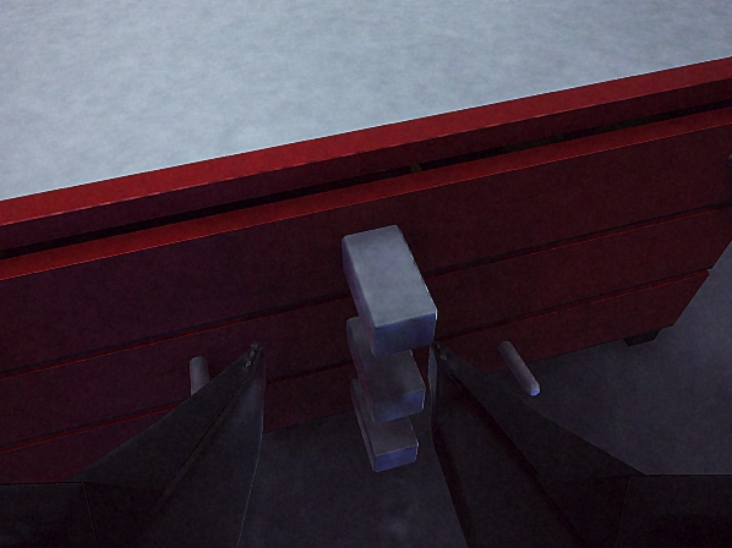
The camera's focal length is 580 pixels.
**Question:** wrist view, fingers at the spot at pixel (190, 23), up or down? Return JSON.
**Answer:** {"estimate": "up"}

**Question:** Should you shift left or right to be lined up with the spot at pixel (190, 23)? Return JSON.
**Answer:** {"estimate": "left"}

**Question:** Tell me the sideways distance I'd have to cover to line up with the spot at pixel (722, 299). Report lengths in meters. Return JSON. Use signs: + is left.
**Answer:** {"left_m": -0.167}

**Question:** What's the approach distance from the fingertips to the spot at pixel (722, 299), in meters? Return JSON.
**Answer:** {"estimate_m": 0.114}

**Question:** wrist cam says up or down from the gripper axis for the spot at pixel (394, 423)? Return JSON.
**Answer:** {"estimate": "down"}

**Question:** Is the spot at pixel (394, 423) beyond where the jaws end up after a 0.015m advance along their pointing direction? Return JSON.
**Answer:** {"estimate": true}

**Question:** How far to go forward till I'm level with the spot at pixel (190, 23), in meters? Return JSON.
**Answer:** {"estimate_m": 0.061}

